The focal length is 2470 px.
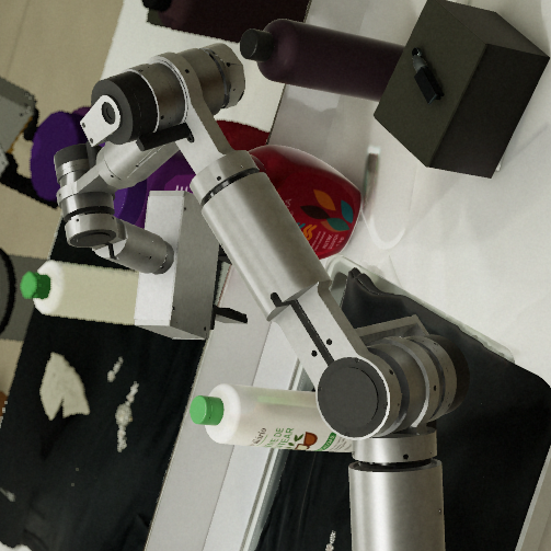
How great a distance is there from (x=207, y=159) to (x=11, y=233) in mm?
626

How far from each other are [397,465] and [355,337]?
12.0cm

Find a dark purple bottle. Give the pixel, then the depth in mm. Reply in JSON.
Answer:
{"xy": [371, 73], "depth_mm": 2752}

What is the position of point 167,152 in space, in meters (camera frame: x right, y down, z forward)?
(-0.101, -0.114, 2.294)

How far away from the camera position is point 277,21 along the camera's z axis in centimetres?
270.9

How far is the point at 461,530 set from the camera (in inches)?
105.13

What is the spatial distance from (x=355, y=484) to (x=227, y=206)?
267mm

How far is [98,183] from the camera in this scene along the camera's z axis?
239.4 cm

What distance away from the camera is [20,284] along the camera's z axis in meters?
2.766

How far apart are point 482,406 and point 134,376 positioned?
17.87 inches

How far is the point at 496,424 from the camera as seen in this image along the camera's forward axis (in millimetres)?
2645

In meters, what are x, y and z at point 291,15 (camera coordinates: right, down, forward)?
(0.019, -0.299, 2.845)

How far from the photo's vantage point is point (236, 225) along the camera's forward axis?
212.0 centimetres

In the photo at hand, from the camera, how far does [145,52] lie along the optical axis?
108.34 inches

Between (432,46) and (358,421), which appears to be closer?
(358,421)

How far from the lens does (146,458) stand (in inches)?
116.12

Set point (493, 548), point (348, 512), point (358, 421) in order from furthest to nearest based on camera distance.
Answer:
point (348, 512) > point (493, 548) > point (358, 421)

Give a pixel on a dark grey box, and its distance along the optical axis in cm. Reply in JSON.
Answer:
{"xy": [475, 131], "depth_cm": 264.8}

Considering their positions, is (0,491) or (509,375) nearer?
(509,375)
